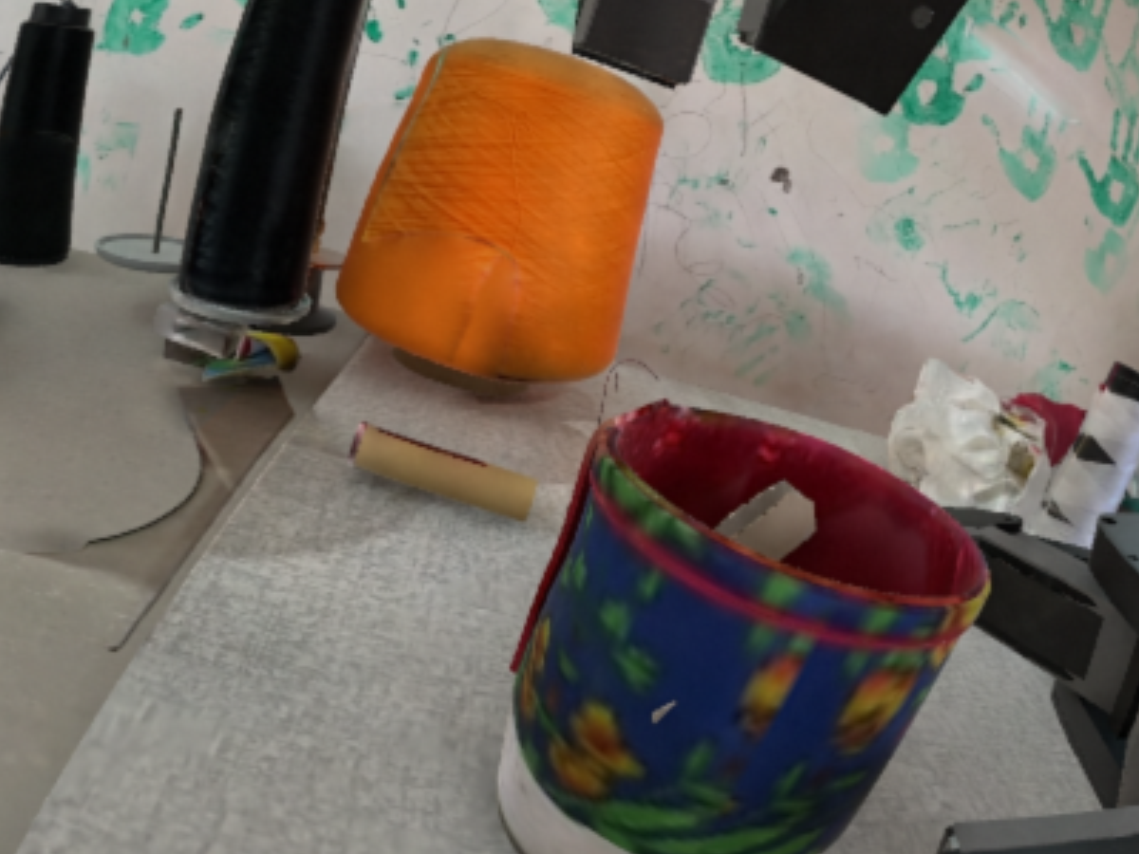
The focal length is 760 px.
**need width of the large orange yarn cone near 531,234
(in cm) No need to be exact. Say it as you would aloud.**
Fourteen centimetres.

**Looking at this photo, what's the depth of the tall black thread cone near 286,21? (in cm) No need to be exact. Say it as you would aloud.**
Thirty centimetres.

**dist the blue floral cup near 718,801 to the thread stand near 320,260? (in cm) No need to be exact. Say it as you would aloud.**
Forty-three centimetres.

**Calculate the distance from the tall black thread cone near 286,21 to the black thread cone near 46,101. (in cm) No need to be exact. Say it as you would aloud.**
Twenty-five centimetres.

**what depth is the thread stand near 320,260 at
(in cm) No need to be exact. Say it as you would aloud.**
Forty-six centimetres.

**Along the viewing direction, how far away is the blue floral cup? (in cm) No need to be exact. Say it as you would aloud.**
Twelve centimetres.

